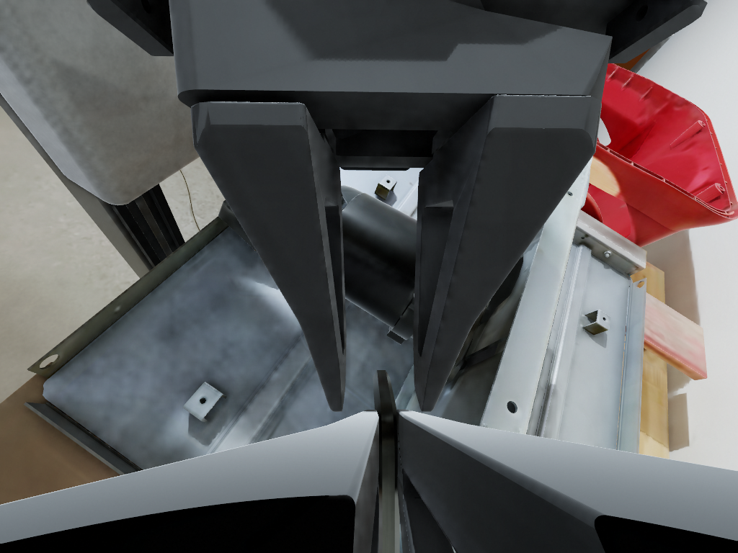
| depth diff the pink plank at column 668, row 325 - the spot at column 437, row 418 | 18.0 in |
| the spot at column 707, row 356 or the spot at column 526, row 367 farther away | the spot at column 707, row 356 |
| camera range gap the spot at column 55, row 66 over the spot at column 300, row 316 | 7.3 in |
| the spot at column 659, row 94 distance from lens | 28.6 in |
